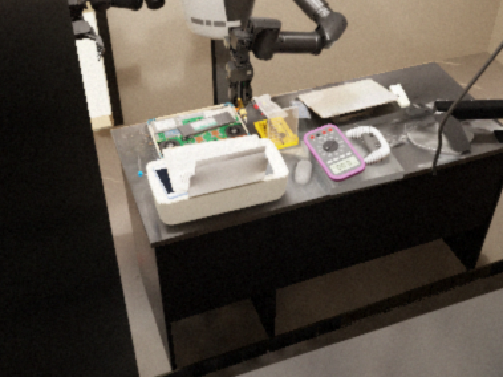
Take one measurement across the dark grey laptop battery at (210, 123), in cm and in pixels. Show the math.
Physical size: about 21.3 cm
Edges: (180, 133), (233, 116)
Apparent size = sqrt((233 - 180)^2 + (133 - 116)^2) = 56 px
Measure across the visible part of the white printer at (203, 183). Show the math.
Physical size: about 43.3 cm
Edges: (152, 195), (286, 165)
Apparent size = sqrt((286 - 152)^2 + (195 - 165)^2) = 137 px
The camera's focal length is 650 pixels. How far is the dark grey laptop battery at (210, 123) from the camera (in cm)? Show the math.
Depth = focal length * physical size / apparent size = 650 * 21.3 / 56 = 247.2 cm
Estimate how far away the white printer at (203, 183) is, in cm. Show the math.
Depth = focal length * physical size / apparent size = 650 * 43.3 / 137 = 205.4 cm
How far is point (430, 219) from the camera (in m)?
2.512
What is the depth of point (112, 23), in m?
3.227
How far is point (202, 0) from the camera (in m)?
2.298
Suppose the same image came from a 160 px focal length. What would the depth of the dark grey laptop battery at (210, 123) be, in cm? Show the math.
Depth = focal length * physical size / apparent size = 160 * 21.3 / 56 = 60.9 cm
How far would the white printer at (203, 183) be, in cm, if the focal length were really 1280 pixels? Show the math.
Depth = focal length * physical size / apparent size = 1280 * 43.3 / 137 = 404.6 cm
